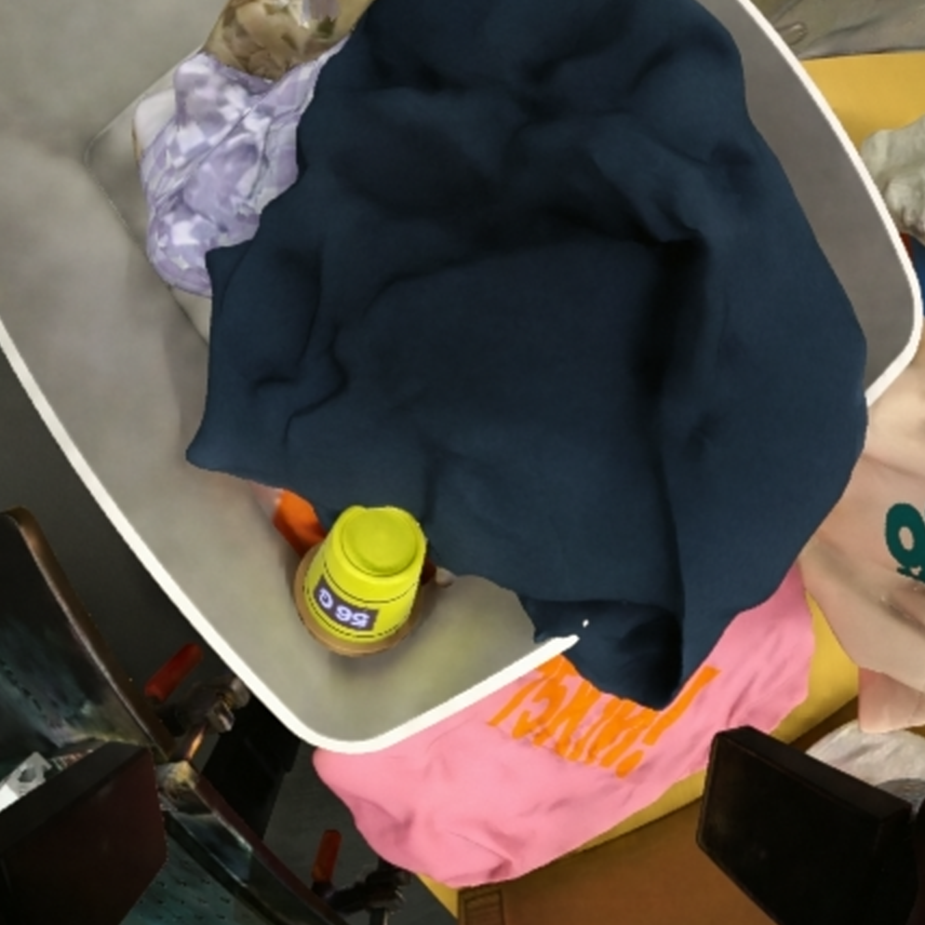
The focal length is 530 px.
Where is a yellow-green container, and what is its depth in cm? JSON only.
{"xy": [355, 597], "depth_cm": 18.1}
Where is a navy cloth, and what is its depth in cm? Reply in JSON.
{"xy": [521, 297], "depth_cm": 13.0}
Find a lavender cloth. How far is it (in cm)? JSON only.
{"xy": [217, 115], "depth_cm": 18.5}
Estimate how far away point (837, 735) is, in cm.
29.3
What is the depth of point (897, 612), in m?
0.182
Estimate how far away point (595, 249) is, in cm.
12.1
